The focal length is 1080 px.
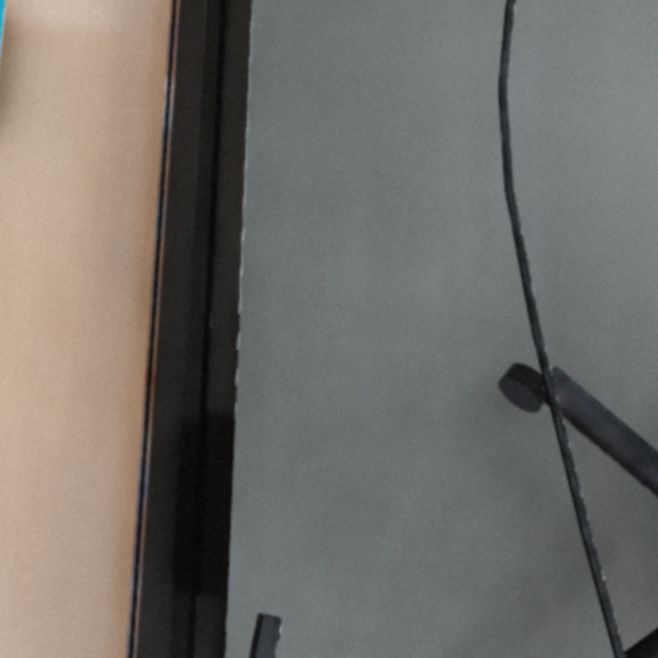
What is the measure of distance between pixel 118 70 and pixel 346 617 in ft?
3.036

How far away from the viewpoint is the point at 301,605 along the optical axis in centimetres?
112.8

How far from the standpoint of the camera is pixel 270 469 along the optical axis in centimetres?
115.3

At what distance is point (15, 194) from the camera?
0.910ft

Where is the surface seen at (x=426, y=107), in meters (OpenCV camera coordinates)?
(0.121, -0.274, 1.324)

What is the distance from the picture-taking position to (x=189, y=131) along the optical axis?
0.275 metres

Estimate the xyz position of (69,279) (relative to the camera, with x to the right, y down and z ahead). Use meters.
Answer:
(-0.066, -0.013, 0.276)

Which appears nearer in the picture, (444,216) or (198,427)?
(198,427)

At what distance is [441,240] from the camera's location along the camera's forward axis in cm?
128.4

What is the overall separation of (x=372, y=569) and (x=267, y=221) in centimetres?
40.0

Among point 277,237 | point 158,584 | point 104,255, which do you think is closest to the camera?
point 158,584

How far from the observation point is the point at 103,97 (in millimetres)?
291

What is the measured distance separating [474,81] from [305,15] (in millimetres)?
229

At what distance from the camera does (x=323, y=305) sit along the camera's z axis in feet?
3.994

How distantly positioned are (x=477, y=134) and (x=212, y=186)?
3.603 ft

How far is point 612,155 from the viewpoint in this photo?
1.392 meters

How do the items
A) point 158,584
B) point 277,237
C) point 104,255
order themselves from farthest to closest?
point 277,237, point 104,255, point 158,584

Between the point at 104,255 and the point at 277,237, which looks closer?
the point at 104,255

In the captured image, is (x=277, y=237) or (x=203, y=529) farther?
(x=277, y=237)

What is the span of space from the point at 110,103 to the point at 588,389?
1.078 metres

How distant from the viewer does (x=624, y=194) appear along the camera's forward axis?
138.3 cm

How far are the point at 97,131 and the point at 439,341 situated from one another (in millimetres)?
983

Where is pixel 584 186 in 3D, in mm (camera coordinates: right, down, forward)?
(326, -181, 1366)
